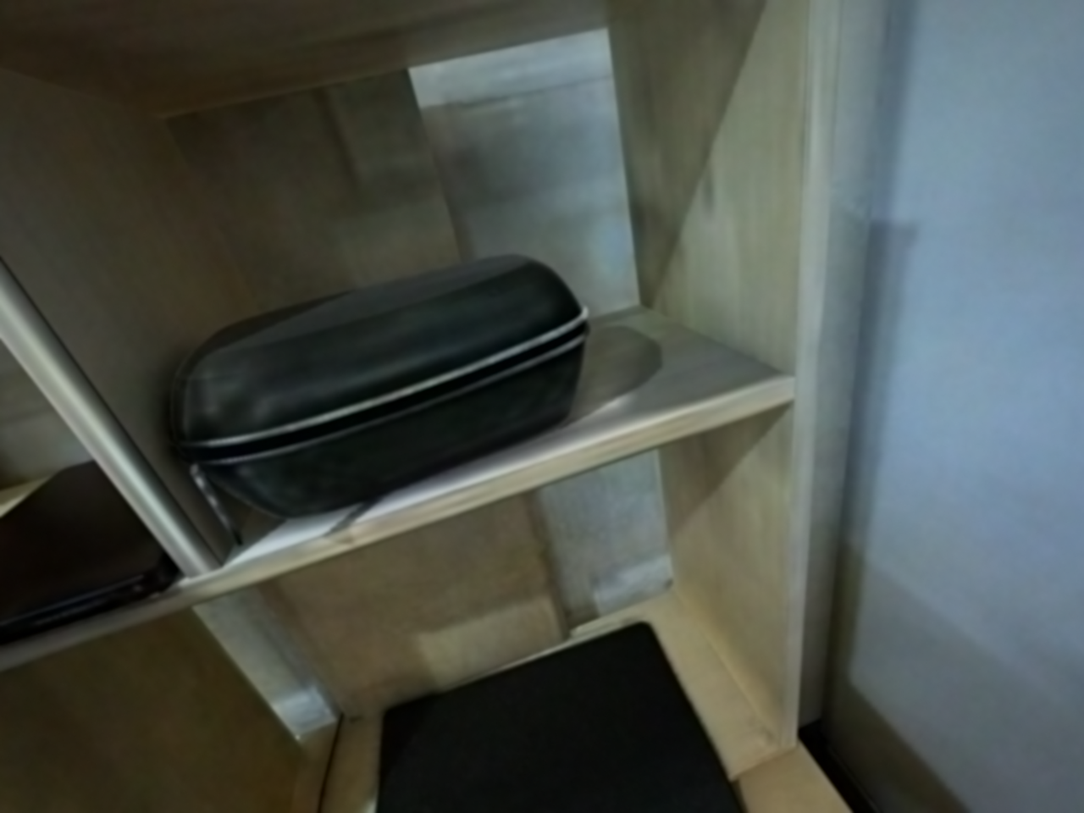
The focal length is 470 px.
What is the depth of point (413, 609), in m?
0.608
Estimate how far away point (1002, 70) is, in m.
0.454
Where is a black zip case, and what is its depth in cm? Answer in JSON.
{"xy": [379, 381], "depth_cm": 25.4}
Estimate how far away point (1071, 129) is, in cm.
42.1
